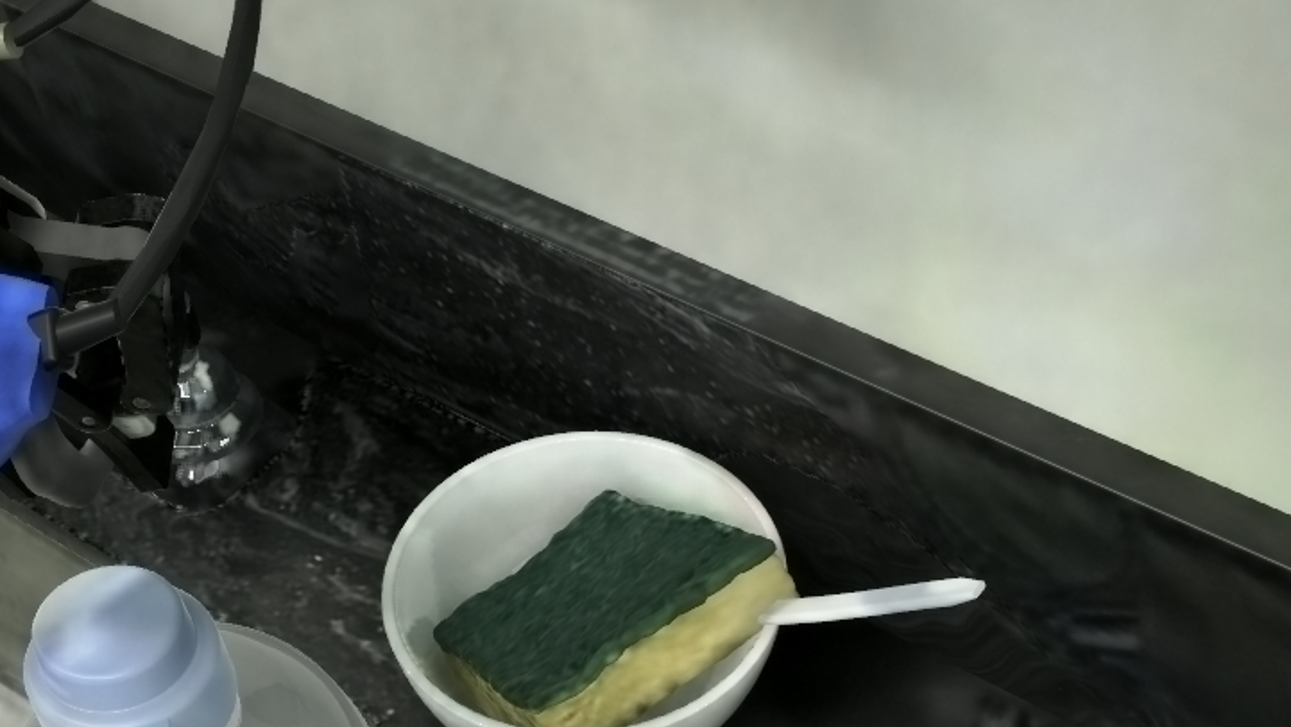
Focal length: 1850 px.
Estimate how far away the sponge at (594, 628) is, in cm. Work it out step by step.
Actual size ≈ 9.0 cm
Opposite edges: (487, 712), (728, 524)
Size in the image = √((728 − 487)² + (712 − 524)²) = 306 px
Depth = focal length × actual size / size in the image = 1850 × 9.0 / 306 = 54.4 cm
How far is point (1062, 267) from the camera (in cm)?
46.5
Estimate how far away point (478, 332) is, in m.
0.615
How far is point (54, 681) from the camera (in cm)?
25.4
